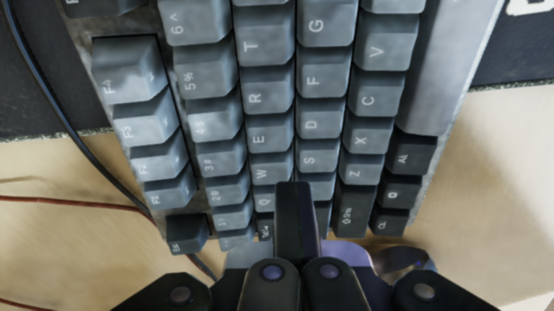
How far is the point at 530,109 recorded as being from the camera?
6.91 inches

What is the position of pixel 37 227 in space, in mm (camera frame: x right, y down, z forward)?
(-153, 46, 250)

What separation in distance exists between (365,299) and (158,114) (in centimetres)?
8.8

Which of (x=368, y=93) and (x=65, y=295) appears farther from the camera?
(x=65, y=295)

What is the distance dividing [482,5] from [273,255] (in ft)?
0.288

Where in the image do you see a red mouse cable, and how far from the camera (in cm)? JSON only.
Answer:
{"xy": [19, 199], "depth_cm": 21.0}

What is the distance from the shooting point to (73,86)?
0.164m

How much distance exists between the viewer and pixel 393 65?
4.81 inches

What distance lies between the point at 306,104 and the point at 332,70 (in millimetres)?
17

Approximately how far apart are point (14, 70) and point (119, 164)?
2.59 inches

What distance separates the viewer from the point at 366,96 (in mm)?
132

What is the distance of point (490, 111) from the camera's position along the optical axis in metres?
0.177

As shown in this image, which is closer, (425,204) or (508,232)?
(425,204)

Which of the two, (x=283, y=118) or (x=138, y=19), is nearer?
(x=138, y=19)

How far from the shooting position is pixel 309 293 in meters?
0.079

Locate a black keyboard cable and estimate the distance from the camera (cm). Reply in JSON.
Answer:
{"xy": [34, 74], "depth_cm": 15.3}

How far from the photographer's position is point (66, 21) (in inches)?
4.52

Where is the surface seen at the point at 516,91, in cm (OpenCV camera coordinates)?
(10.3, -2.8, 16.9)

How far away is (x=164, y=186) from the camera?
0.156 metres
